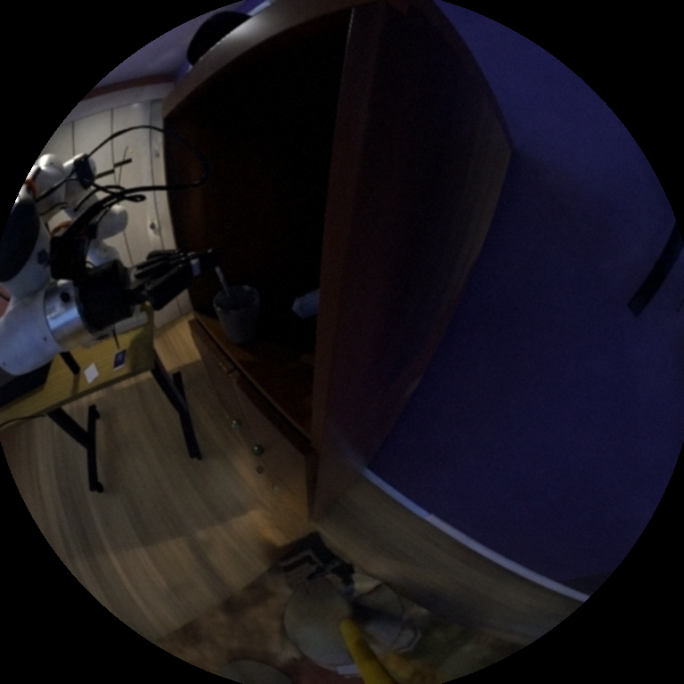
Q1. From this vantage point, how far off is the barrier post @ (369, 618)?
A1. 0.592 m

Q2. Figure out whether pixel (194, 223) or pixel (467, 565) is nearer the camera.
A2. pixel (194, 223)

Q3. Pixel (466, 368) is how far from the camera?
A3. 0.547 m

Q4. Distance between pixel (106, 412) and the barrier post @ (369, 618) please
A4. 2.091 m

